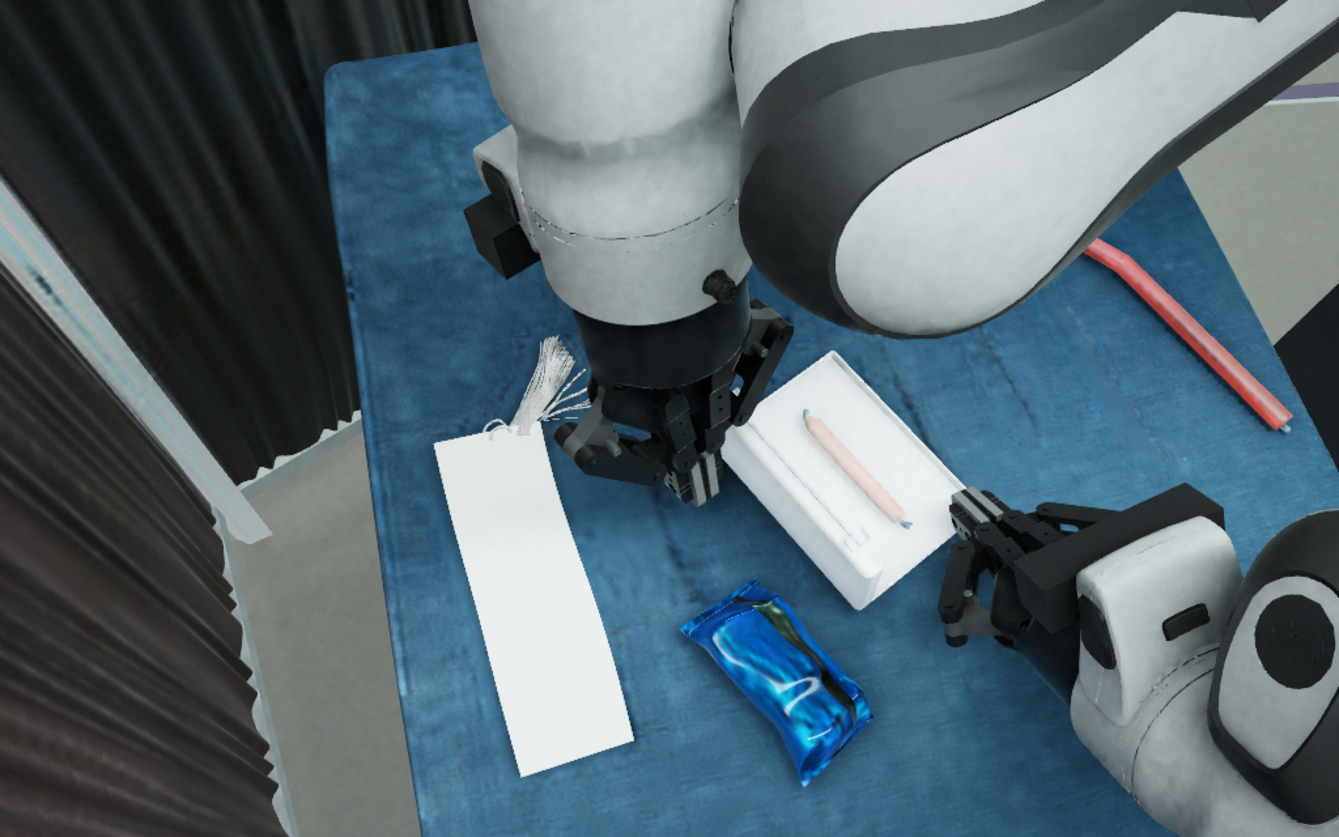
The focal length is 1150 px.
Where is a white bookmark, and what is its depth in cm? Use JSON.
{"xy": [539, 597], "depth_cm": 67.4}
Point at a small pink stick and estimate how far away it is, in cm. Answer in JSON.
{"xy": [811, 427], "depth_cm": 71.6}
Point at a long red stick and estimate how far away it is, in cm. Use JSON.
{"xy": [1159, 298], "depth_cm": 76.7}
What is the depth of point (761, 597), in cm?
65.8
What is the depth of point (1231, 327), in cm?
77.4
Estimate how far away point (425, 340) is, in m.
0.747
